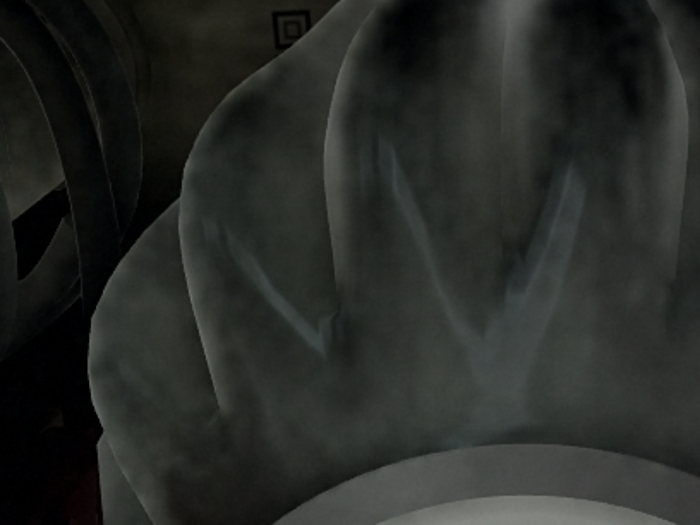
[INFO] farthest of the surface at (357, 115) and the surface at (616, 503): The surface at (357, 115).
[INFO] spatial distance the surface at (623, 462) to the surface at (368, 71): 35 mm.
[INFO] nearest to cam (the surface at (0, 26)|the surface at (623, 462)): The surface at (623, 462).
[INFO] nearer the camera, the surface at (647, 508) or the surface at (695, 62): The surface at (647, 508).
[INFO] the surface at (647, 508) / the surface at (695, 62) distance: 48 mm.
